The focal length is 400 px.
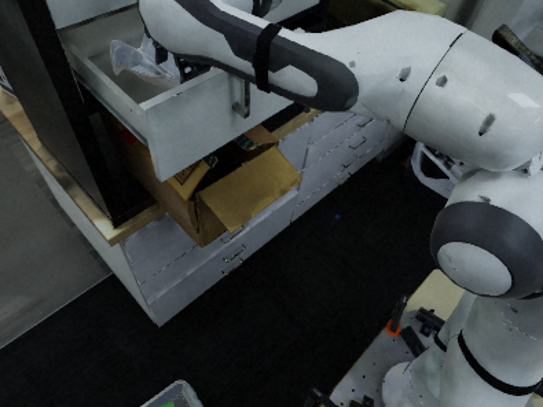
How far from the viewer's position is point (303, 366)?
1.743 m

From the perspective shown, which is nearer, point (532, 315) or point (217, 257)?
point (532, 315)

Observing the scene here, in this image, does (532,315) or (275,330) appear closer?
(532,315)

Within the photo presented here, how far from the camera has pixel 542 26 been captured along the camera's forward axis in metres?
1.575

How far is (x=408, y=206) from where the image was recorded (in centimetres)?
227.8

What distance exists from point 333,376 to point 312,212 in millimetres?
835

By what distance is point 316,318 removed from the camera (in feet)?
6.127

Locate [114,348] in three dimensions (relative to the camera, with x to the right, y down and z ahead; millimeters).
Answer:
(-651, 604, 1740)

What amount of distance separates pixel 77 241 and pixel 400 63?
1.996 metres

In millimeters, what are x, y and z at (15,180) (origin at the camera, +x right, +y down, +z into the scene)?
(-1347, -123, 2188)

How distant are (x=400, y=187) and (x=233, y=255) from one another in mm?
1173

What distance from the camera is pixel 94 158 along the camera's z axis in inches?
34.37

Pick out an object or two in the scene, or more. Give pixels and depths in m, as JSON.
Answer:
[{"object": "white drawer", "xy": [312, 169], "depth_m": 1.742}, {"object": "counter drawer", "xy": [370, 153], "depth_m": 2.220}]

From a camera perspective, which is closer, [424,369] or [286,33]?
[286,33]

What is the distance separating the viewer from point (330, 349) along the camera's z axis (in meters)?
1.790

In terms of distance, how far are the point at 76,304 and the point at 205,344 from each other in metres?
0.603

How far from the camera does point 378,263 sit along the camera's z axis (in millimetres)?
2054

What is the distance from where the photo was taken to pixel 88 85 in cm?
74.9
